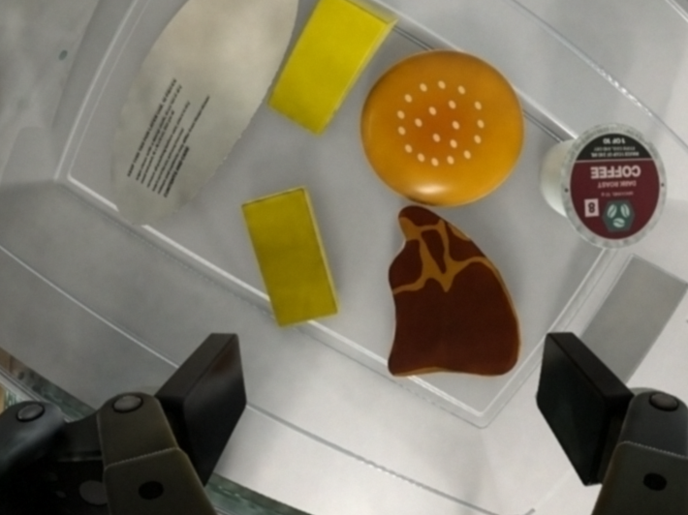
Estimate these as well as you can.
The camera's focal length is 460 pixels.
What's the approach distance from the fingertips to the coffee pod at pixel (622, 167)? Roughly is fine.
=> 0.05 m
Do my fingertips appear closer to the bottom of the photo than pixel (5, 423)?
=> Nope
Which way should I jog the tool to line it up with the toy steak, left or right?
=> Right
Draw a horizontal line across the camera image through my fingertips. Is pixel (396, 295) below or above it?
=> Above
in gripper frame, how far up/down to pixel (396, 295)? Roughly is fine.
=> Down: 0.01 m
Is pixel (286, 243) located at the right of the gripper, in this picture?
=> Nope
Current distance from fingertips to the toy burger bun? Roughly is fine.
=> 0.10 m
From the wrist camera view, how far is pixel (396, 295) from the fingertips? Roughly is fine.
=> 0.09 m
